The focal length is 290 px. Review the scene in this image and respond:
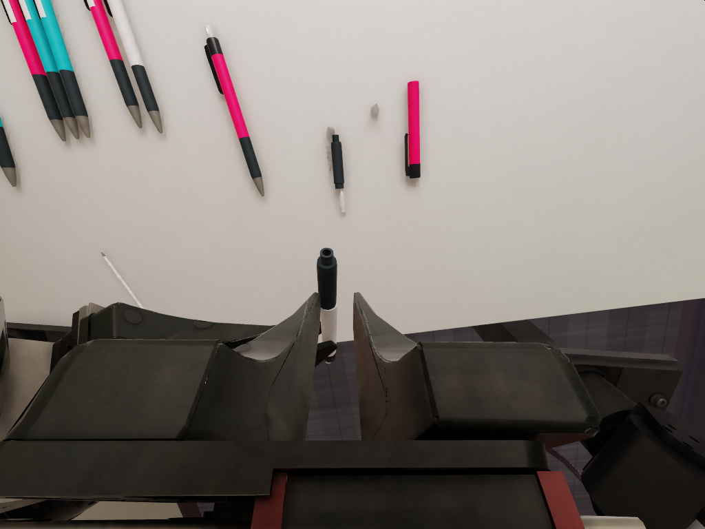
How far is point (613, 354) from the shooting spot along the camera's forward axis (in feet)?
1.043

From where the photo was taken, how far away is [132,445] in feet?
0.094

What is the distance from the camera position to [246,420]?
0.158 ft

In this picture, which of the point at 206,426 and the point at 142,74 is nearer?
the point at 206,426

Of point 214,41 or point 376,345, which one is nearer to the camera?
point 376,345

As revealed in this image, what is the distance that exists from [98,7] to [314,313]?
0.318 m

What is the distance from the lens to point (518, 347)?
0.037 meters

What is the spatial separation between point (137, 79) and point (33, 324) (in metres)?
0.288

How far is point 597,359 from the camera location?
0.315 m

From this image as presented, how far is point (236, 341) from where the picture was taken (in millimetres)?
163

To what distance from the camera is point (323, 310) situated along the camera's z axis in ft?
0.522

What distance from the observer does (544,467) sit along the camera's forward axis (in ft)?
0.097

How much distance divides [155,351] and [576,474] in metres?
0.488

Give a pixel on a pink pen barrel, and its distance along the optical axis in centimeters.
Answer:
[412, 104], 24.7 centimeters

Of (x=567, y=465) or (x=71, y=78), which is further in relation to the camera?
(x=567, y=465)

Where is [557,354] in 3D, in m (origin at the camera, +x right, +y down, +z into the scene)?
(0.026, 0.011, 0.036)

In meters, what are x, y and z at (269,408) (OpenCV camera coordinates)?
(-0.018, 0.031, 0.062)

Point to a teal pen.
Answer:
(51, 28)

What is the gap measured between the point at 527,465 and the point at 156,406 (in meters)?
0.040
